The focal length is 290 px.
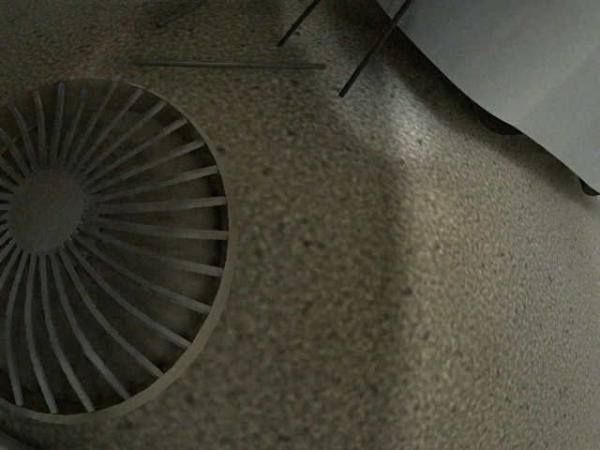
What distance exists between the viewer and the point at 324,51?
0.354m

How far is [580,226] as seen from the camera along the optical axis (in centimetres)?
43.1

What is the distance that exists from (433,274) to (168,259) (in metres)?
0.233

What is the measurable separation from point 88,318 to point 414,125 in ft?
1.254

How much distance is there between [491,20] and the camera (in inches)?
8.50

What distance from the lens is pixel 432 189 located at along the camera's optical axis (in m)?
0.303

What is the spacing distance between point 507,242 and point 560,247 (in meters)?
0.184

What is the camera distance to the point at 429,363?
222 millimetres

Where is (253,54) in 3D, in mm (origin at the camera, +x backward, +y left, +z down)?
(-311, 56, -206)

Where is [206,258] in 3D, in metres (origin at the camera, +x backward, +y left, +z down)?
(-0.152, 0.050, 0.018)

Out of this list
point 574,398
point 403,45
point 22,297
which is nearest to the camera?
point 22,297

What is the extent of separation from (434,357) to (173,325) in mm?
217

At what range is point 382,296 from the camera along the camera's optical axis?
0.235 m

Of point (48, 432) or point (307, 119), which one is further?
point (307, 119)

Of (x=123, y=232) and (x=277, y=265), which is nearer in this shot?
(x=123, y=232)

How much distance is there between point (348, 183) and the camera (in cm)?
27.1

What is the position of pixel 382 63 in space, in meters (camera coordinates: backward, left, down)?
(-0.386, -0.125, -0.244)

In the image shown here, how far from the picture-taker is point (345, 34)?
39.4 cm

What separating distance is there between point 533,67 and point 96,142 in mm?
408

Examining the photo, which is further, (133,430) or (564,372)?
(564,372)

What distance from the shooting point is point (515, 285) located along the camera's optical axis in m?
0.291

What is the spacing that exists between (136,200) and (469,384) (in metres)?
0.319

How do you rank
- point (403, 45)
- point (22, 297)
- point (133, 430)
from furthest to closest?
1. point (403, 45)
2. point (133, 430)
3. point (22, 297)
